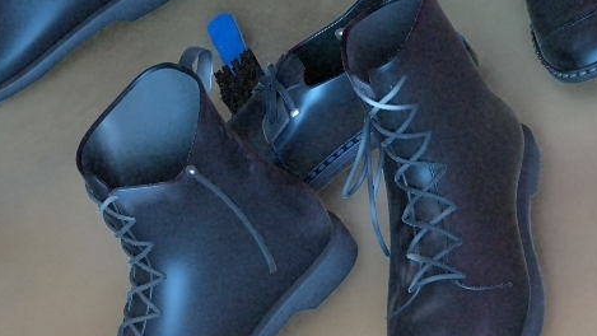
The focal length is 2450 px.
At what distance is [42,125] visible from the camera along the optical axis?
1.956 m

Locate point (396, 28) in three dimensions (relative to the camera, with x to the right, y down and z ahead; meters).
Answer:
(0.062, -0.089, 1.558)

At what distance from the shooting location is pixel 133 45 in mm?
1979

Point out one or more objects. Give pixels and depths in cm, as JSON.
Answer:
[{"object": "tall black boot", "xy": [219, 299], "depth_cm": 157.4}]

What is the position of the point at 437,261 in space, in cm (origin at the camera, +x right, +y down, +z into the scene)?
(8.4, 5.7, 148.7)

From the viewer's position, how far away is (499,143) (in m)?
1.558

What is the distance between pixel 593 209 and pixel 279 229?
0.667 feet

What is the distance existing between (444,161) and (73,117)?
512mm

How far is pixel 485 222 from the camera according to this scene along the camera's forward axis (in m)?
1.512

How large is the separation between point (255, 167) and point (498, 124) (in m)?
0.159

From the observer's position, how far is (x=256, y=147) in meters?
1.685

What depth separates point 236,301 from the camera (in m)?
1.581

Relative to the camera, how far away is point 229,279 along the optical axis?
1.576 metres

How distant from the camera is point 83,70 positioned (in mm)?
1987

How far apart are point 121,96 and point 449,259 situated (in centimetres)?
24.8
